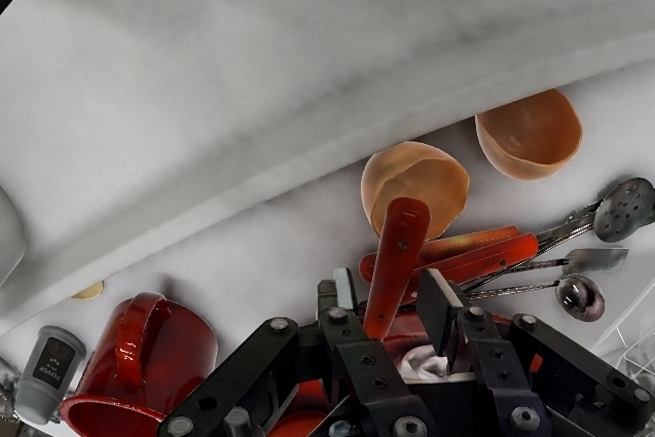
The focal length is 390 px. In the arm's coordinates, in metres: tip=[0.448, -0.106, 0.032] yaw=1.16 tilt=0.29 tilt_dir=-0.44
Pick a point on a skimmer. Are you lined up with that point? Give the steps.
Skimmer: at (615, 194)
Spot straight below the gripper: (381, 274)
Offset right in the image ≈ 0.135 m
Offset up in the image ≈ 0.039 m
Image right, in the arm's axes = (cos(yaw), sin(yaw)) = (cos(1.16), sin(1.16)) = (0.399, 0.917)
Image up, in the arm's axes = (-sin(yaw), cos(yaw)) = (-0.917, 0.399)
Move = offset right × image right + offset up × image up = 0.135 × (0.399, 0.917) + 0.039 × (-0.917, 0.399) = (0.018, 0.139) m
Target = tip + move = (0.448, -0.106) + (0.018, 0.139) = (0.466, 0.033) m
Length of the move = √(0.018² + 0.139²) = 0.140 m
Lined up (within 0.02 m)? 0.140 ≥ 0.02, so no
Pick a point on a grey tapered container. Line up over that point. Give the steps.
Grey tapered container: at (48, 367)
Spot straight below the gripper: (381, 274)
Offset right in the image ≈ -0.221 m
Offset up in the image ≈ -0.092 m
Image right, in the arm's axes = (cos(yaw), sin(yaw)) = (cos(1.16), sin(1.16)) = (0.399, 0.917)
Image up, in the arm's axes = (-sin(yaw), cos(yaw)) = (-0.917, 0.399)
Move = offset right × image right + offset up × image up = -0.221 × (0.399, 0.917) + (-0.092) × (-0.917, 0.399) = (-0.004, -0.239) m
Target = tip + move = (0.448, -0.106) + (-0.004, -0.239) = (0.444, -0.345) m
Length of the move = √((-0.004)² + (-0.239)²) = 0.239 m
Lined up before the move (within 0.02 m)? 0.239 ≥ 0.02, so no
